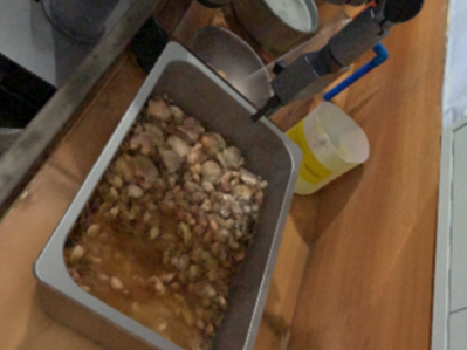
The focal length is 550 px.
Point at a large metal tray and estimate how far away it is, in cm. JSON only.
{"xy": [258, 137], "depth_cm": 106.8}
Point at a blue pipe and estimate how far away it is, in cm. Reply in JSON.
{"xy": [344, 83], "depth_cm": 145.6}
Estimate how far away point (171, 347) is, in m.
0.72
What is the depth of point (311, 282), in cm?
112.4
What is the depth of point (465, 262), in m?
0.81
